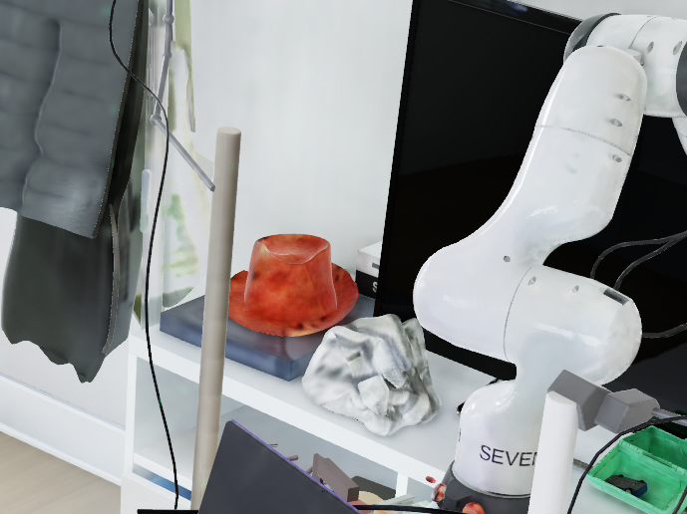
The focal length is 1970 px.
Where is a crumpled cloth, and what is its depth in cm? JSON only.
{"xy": [398, 390], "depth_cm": 296.7}
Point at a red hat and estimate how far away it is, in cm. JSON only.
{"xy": [285, 303], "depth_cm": 320.7}
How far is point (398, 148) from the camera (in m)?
3.09
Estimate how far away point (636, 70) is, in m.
2.10
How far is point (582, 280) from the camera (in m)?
2.07
